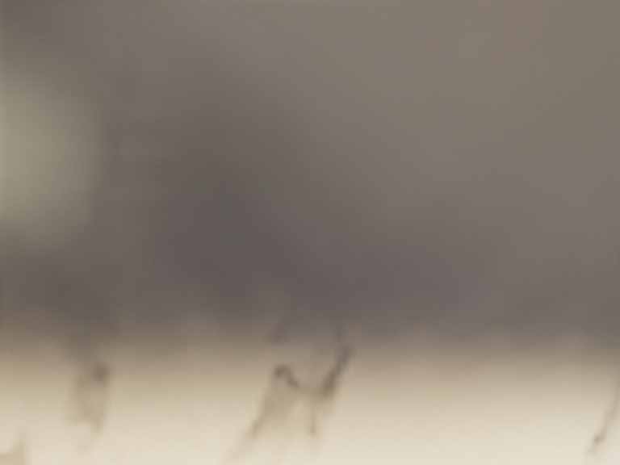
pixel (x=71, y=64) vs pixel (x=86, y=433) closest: Pixel (x=71, y=64)
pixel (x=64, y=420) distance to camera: 801 millimeters
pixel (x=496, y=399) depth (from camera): 775 millimeters
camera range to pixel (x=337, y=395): 780 millimeters
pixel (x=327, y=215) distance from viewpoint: 706 millimeters
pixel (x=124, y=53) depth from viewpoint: 656 millimeters
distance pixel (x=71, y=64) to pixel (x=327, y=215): 113 millimeters
